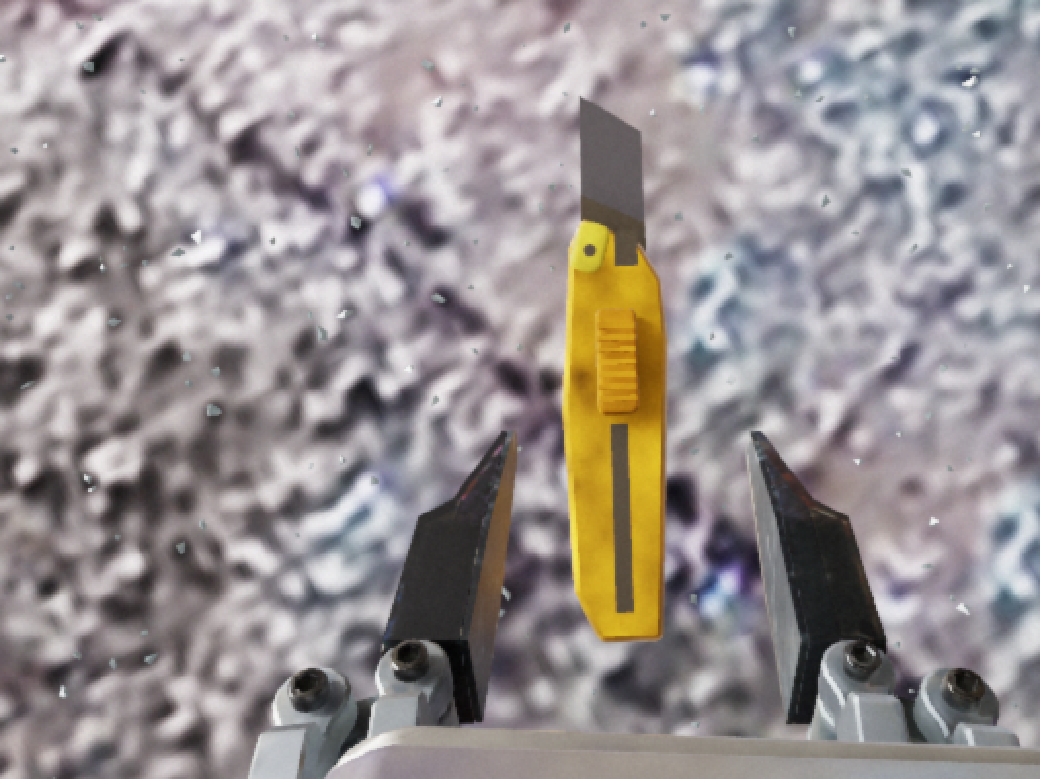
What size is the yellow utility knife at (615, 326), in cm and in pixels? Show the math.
Actual size ~ 13.4 cm
Edges: (611, 641), (619, 119)
Size in the image = sqrt((619 - 611)**2 + (641 - 119)**2) = 522 px
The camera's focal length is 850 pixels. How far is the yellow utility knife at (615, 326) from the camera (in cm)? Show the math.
Depth = focal length * actual size / size in the image = 850 * 13.4 / 522 = 21.8 cm
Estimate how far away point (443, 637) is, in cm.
12.3
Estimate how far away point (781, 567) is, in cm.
13.8
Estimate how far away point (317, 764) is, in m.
0.103
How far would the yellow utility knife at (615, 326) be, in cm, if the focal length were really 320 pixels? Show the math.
Depth = focal length * actual size / size in the image = 320 * 13.4 / 522 = 8.2 cm
